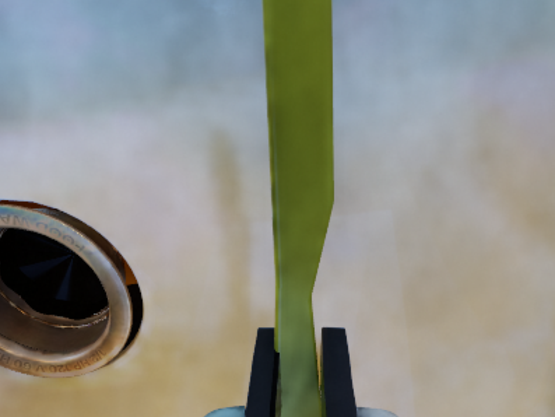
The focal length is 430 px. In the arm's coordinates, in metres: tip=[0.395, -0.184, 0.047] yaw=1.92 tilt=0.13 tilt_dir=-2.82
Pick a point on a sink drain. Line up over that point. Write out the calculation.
Sink drain: pixel (71, 315)
Spot straight below the gripper: (300, 222)
Offset right in the image ≈ -0.157 m
Offset up in the image ≈ -0.084 m
Image right, in the arm's axes = (cos(yaw), sin(yaw)) = (cos(1.92), sin(1.92)) = (-0.342, 0.940)
Image up, in the arm's axes = (-sin(yaw), cos(yaw)) = (-0.940, -0.342)
Move = offset right × image right + offset up × image up = -0.157 × (-0.342, 0.940) + (-0.084) × (-0.940, -0.342) = (0.133, -0.119) m
New position = tip + move = (0.395, -0.184) + (0.133, -0.119) = (0.528, -0.303) m
Distance to move = √(0.133² + (-0.119)²) = 0.178 m
Lined up before the move (within 0.02 m)? 0.178 ≥ 0.02, so no
